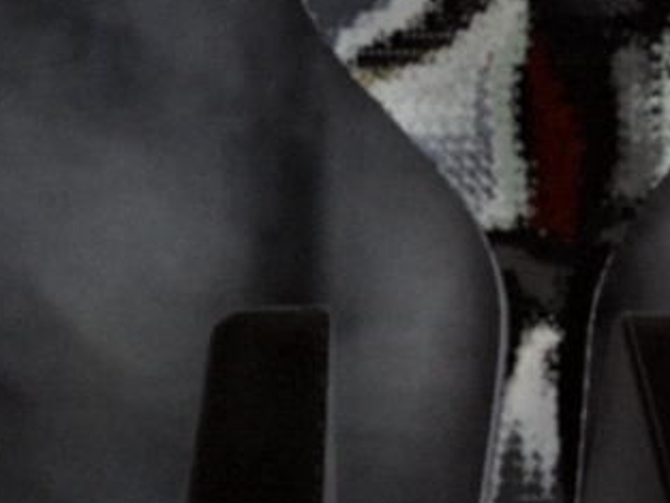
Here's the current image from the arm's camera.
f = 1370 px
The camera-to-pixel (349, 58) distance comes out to 7.2 cm.
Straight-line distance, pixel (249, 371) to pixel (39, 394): 3.1 cm.
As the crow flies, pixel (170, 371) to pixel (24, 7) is 3.0 cm.
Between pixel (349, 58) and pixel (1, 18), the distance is 2.0 cm.
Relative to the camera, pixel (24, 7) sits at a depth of 7.7 cm.
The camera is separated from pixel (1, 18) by 7.7 cm.
